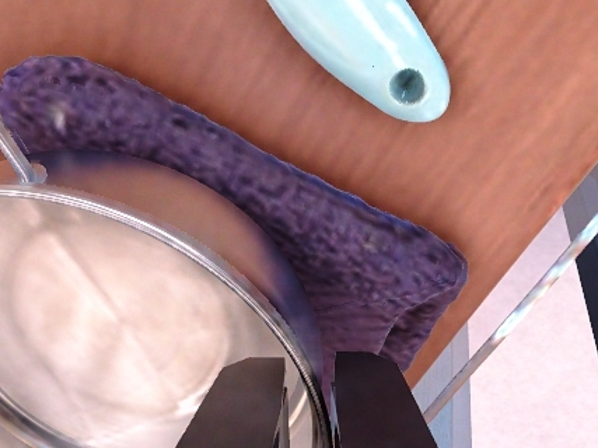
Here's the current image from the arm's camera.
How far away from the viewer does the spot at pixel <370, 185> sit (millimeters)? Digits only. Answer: 169
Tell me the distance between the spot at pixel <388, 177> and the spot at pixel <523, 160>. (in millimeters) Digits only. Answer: 27
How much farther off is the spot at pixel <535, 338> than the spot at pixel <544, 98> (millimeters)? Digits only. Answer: 899
